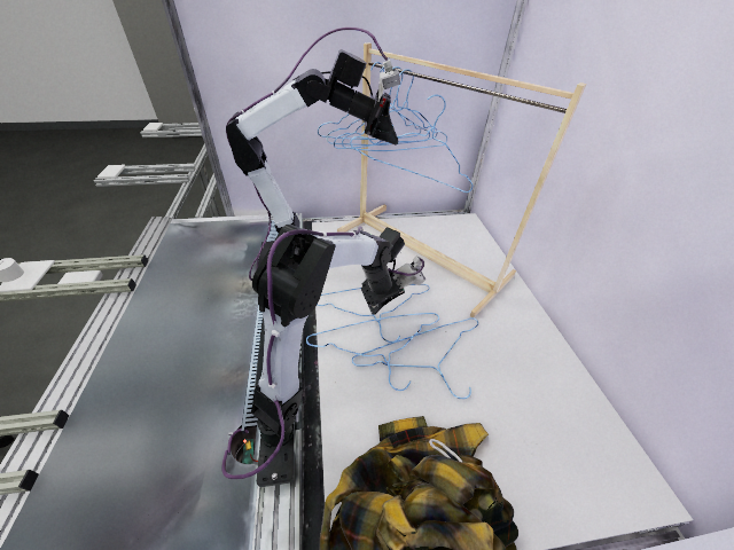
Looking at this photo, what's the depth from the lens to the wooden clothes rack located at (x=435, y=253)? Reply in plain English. The depth of the wooden clothes rack located at (x=435, y=253) is 1160mm.
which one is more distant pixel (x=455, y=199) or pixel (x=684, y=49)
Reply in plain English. Of pixel (x=455, y=199) and pixel (x=684, y=49), the camera is farther from pixel (x=455, y=199).
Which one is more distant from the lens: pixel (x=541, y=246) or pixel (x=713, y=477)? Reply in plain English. Out of pixel (x=541, y=246) and pixel (x=713, y=477), the one further from the camera is pixel (x=541, y=246).
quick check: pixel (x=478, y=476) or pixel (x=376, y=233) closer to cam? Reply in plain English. Of pixel (x=478, y=476) and pixel (x=376, y=233), nearest the camera position is pixel (x=478, y=476).
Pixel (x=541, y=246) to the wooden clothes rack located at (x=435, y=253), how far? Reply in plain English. The distance of pixel (x=541, y=246) from the wooden clothes rack located at (x=435, y=253) is about 331mm.
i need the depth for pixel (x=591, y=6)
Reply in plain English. The camera sees pixel (x=591, y=6) at a depth of 789mm.
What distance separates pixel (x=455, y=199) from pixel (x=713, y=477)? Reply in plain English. From pixel (x=455, y=199) to pixel (x=713, y=477) it is 1132mm.
